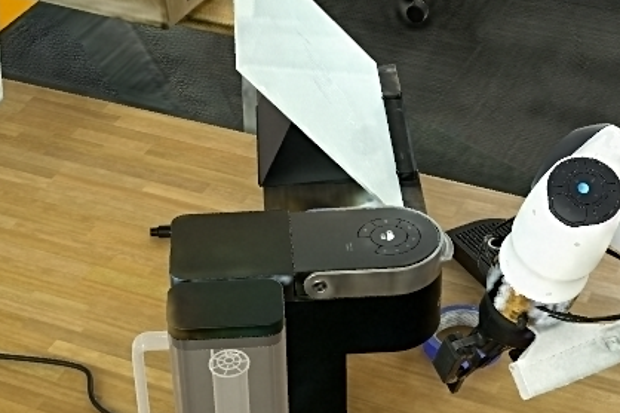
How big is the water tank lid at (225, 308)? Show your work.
Physical size ≈ 12.1 cm
Edge pixels: (166, 312), (284, 306)
Size in the image = √((284 − 166)² + (312 − 306)²) = 118 px
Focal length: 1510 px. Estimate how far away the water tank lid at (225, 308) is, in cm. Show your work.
Depth = focal length × physical size / size in the image = 1510 × 12.1 / 118 = 154.8 cm
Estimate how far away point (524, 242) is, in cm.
139.5
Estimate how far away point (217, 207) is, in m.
2.230
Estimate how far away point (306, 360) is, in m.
1.649
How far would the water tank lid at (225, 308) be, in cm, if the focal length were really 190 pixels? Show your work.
Depth = focal length × physical size / size in the image = 190 × 12.1 / 118 = 19.5 cm
